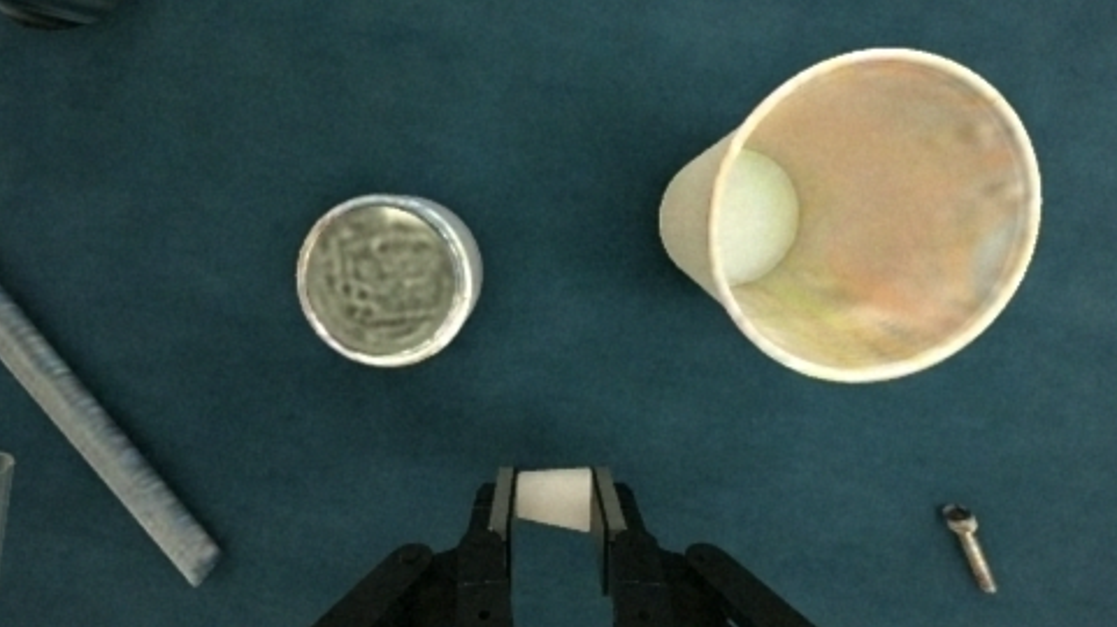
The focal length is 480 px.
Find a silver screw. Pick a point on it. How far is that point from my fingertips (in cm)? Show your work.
Where the fingertips would meet: at (554, 502), depth ≈ 17.3 cm
Silver screw: at (960, 525), depth ≈ 20.5 cm
Forward = object depth − fingertip depth = 20.5 − 17.3 = 3.2 cm
Right of the fingertips ≈ 17.3 cm
Down from the fingertips ≈ 2.5 cm
Total distance = √(forward² + right² + down²) = √(3.2² + 17.3² + 2.5²) = 17.8 cm
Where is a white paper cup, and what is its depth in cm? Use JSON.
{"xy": [916, 203], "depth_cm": 13.7}
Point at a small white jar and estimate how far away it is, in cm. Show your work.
Location: (419, 268)
Edge pixels: (297, 280), (477, 280)
Size in the image = 477 − 297 = 180 px
Physical size ≈ 6.1 cm
Depth = focal length × physical size / size in the image = 480 × 6.1 / 180 = 16.3 cm
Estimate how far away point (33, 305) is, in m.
0.201
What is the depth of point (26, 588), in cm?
21.9
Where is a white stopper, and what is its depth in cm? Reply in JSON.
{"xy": [553, 495], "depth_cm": 16.7}
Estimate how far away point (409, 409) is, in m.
0.207
